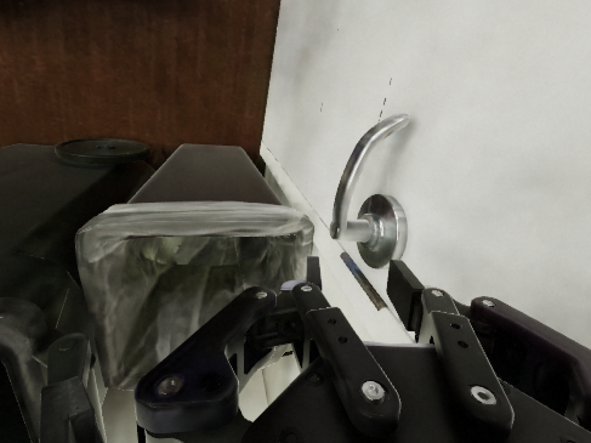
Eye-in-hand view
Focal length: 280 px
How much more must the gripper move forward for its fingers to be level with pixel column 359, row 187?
23.5 centimeters
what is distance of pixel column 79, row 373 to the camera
25.9 centimeters
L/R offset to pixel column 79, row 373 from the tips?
left: 23.6 centimeters
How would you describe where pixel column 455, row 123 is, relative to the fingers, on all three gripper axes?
right: 10.4 centimeters / up: 9.3 centimeters / forward: 10.2 centimeters
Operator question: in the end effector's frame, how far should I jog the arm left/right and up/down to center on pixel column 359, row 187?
right: 4.7 centimeters / up: 1.8 centimeters
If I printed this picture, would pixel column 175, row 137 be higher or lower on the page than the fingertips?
higher
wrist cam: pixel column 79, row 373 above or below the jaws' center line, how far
down: 13.0 centimeters
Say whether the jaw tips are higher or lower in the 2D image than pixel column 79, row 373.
higher
